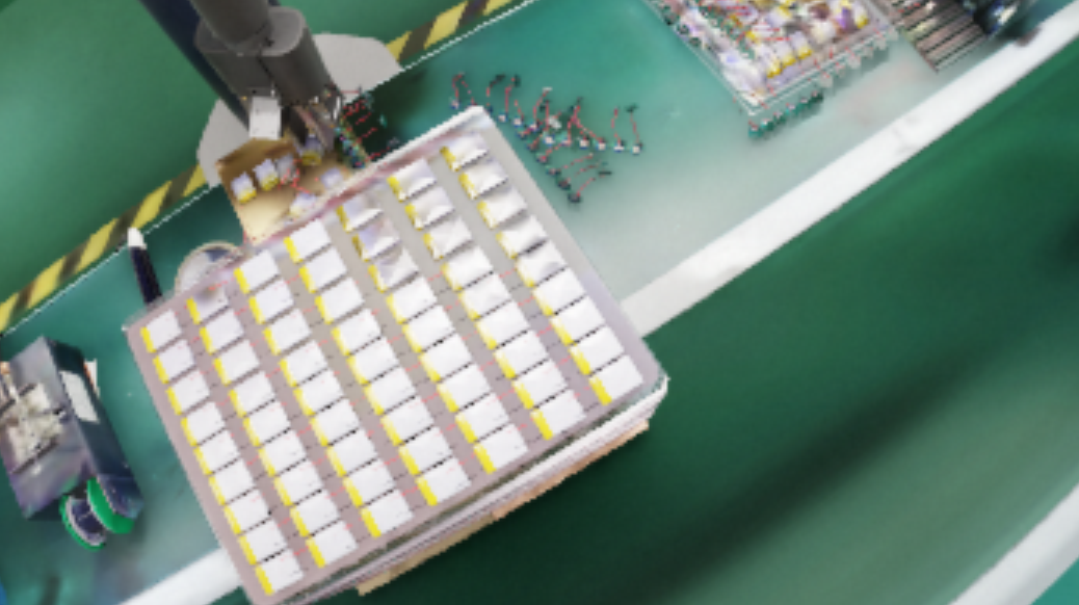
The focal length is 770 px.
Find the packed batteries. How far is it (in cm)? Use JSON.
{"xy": [575, 316], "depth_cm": 48.1}
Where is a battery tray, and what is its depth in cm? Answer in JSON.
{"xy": [590, 288], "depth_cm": 48.9}
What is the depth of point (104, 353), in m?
0.76
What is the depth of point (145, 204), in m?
1.63
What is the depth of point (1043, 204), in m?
0.75
